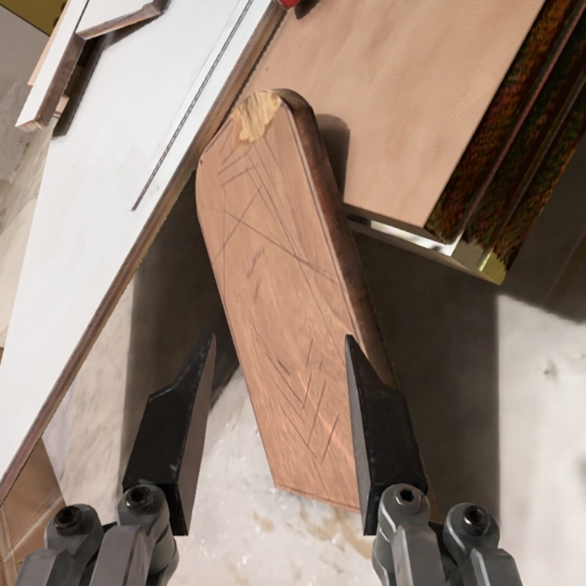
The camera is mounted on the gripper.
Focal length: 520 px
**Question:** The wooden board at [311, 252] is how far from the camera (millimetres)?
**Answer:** Approximately 282 millimetres.

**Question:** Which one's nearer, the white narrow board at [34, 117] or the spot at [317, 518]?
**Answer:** The spot at [317, 518], by the look of it.

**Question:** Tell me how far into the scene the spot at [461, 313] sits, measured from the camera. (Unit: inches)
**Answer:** It's 13.8 inches away.

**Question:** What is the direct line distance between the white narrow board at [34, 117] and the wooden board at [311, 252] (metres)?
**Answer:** Straight line: 0.581 metres.

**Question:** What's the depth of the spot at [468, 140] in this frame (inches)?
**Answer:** Depth: 8.9 inches.

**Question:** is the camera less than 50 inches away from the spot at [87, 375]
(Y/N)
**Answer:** Y

